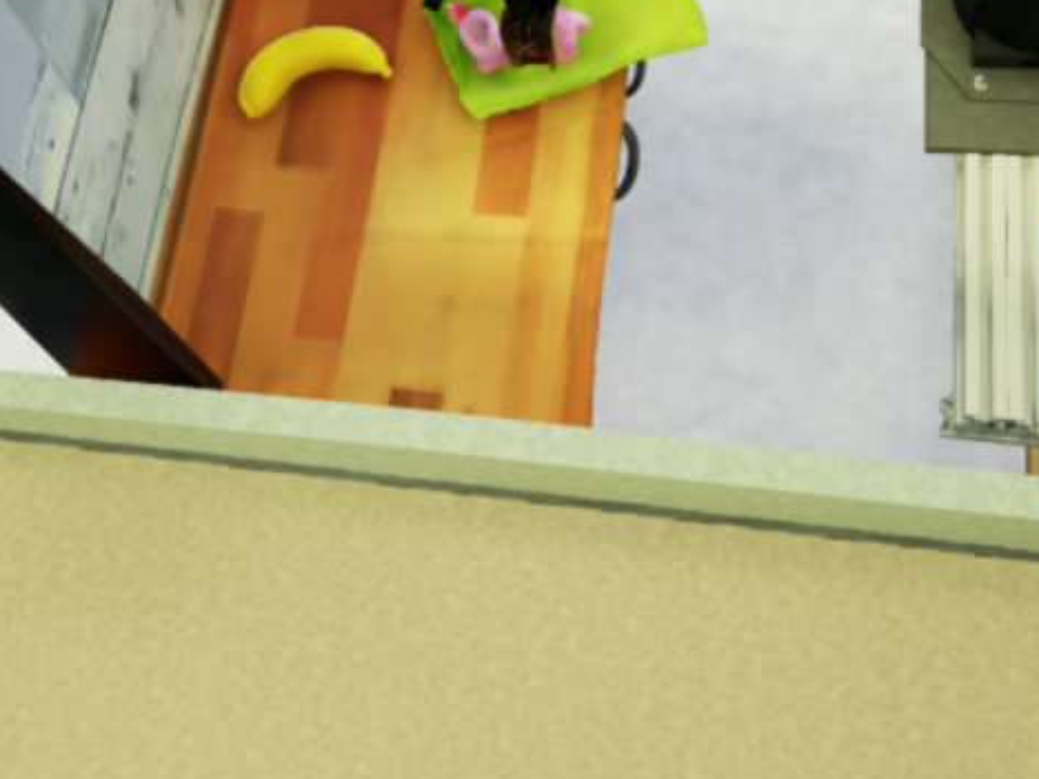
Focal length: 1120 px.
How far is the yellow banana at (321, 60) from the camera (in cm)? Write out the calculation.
Actual span ≈ 8.1 cm
Opposite edges: (240, 86), (374, 44)
Span in pixels = √((374 - 240)² + (86 - 44)²) = 140 px
Distance = focal length × actual span / span in pixels = 1120 × 8.1 / 140 = 64.8 cm
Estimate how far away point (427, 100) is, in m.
0.648
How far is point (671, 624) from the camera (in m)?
0.396
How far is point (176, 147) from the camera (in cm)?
64.6
